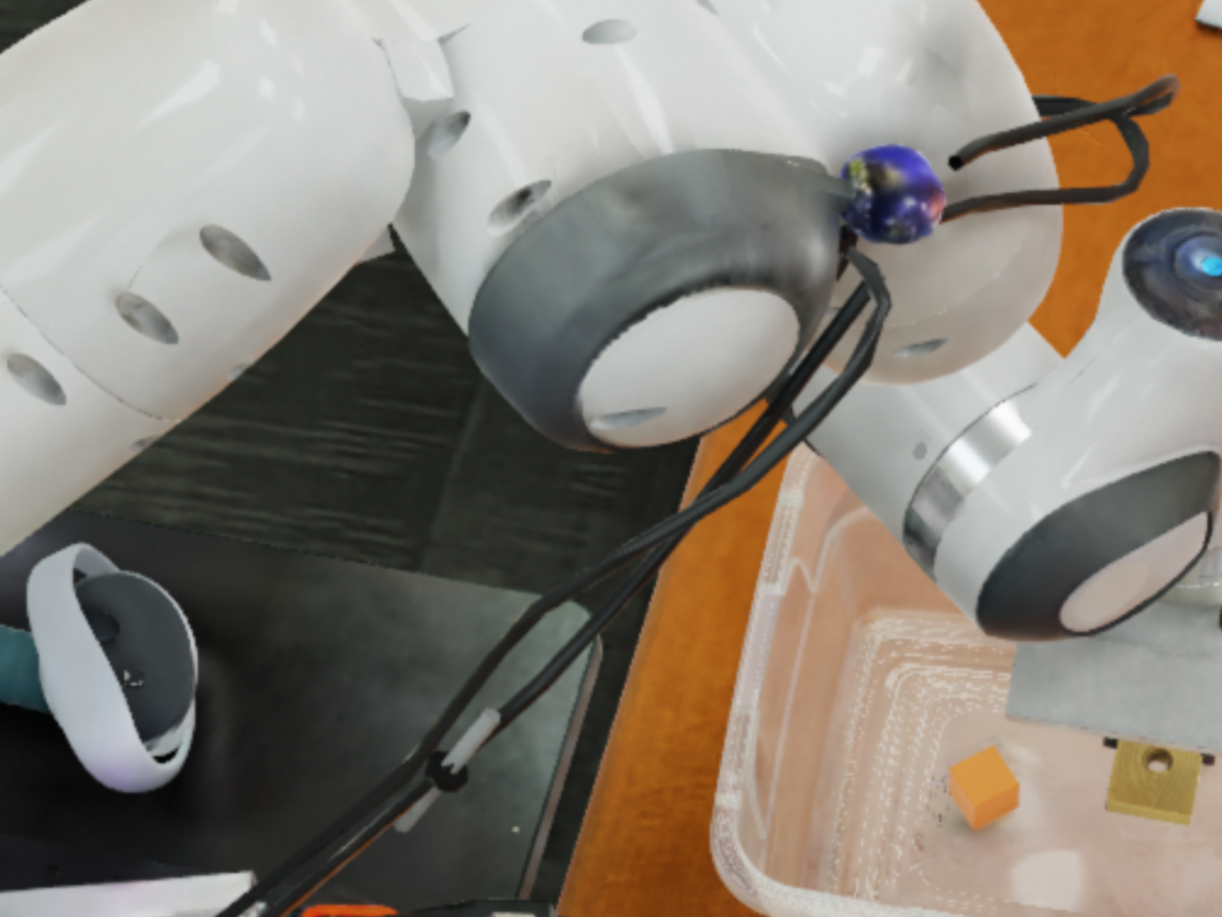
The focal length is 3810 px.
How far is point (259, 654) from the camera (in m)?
1.58
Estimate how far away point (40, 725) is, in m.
1.56
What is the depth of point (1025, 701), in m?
1.55
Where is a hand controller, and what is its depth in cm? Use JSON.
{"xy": [108, 620], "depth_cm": 154.0}
